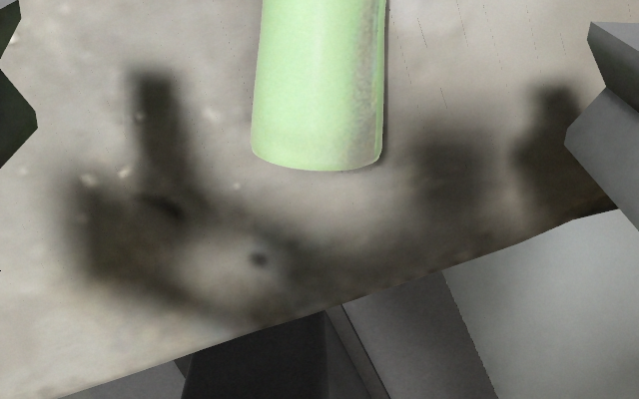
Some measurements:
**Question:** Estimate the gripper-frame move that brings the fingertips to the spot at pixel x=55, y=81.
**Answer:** Left: 63 mm, down: 23 mm, forward: 55 mm.

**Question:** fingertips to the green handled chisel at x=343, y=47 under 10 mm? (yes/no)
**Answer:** No.

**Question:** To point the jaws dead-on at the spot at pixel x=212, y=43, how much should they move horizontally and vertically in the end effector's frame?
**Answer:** Left: 23 mm, down: 13 mm.

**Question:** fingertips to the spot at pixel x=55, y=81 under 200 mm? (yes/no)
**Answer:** Yes.

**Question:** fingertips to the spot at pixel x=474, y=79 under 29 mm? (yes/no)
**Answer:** No.

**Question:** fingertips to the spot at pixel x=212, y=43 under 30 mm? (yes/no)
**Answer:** No.

